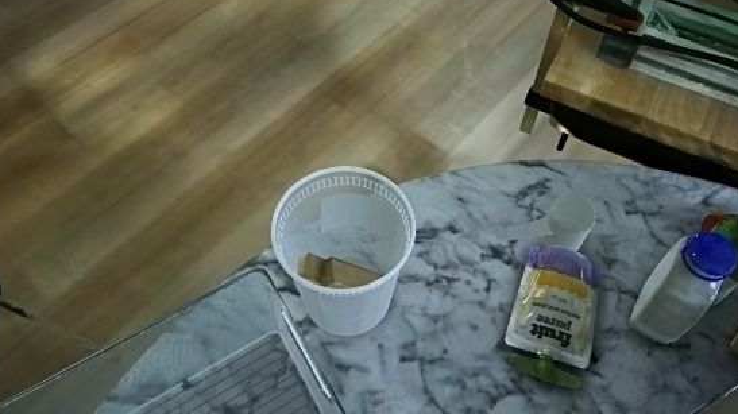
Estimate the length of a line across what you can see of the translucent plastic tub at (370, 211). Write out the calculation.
Physical span ~ 14.1 cm
Opposite edges: (310, 173), (387, 308)
Span in pixels = sqrt((387 - 310)**2 + (308 - 173)**2) = 155 px
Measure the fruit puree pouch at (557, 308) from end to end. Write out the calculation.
Physical span ~ 11.1 cm
Opposite edges: (545, 359), (572, 249)
Span in pixels = sqrt((572 - 545)**2 + (359 - 249)**2) = 113 px
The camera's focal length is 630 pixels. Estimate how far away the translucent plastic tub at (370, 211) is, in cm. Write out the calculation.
Depth = focal length * physical span / span in pixels = 630 * 14.1 / 155 = 57.3 cm
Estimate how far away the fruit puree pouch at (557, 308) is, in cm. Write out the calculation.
Depth = focal length * physical span / span in pixels = 630 * 11.1 / 113 = 61.9 cm
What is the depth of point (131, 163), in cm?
160.1
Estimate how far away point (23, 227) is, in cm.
148.0
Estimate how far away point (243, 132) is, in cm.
167.6
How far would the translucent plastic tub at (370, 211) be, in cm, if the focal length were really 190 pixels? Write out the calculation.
Depth = focal length * physical span / span in pixels = 190 * 14.1 / 155 = 17.3 cm
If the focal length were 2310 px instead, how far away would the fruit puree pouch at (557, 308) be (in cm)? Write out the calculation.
Depth = focal length * physical span / span in pixels = 2310 * 11.1 / 113 = 226.9 cm
